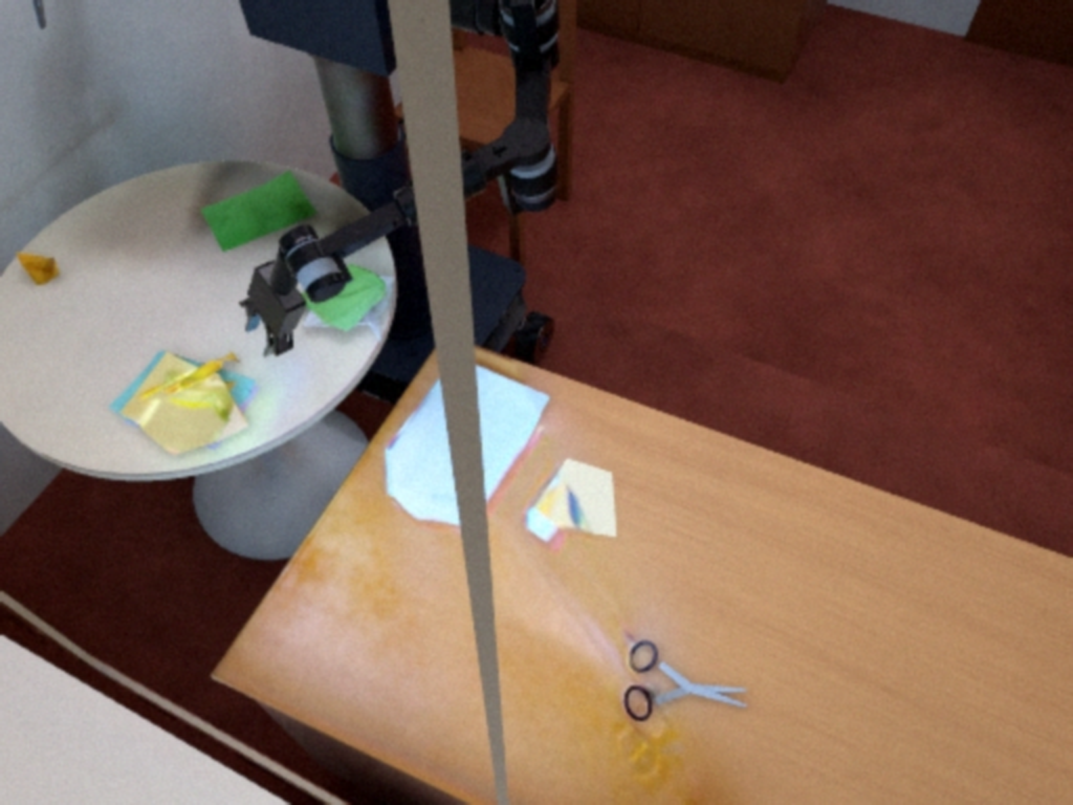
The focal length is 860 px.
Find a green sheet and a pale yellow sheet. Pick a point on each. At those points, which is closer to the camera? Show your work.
Green sheet: pixel (233, 214), depth ≈ 184.0 cm
Pale yellow sheet: pixel (198, 426), depth ≈ 153.4 cm
Compare the depths: 153.4 < 184.0
Answer: pale yellow sheet
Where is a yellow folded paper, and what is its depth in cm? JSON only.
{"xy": [36, 269], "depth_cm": 173.7}
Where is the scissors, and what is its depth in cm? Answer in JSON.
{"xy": [711, 692], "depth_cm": 129.3}
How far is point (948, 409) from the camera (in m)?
2.426
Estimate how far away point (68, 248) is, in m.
1.794
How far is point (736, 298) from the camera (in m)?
2.666
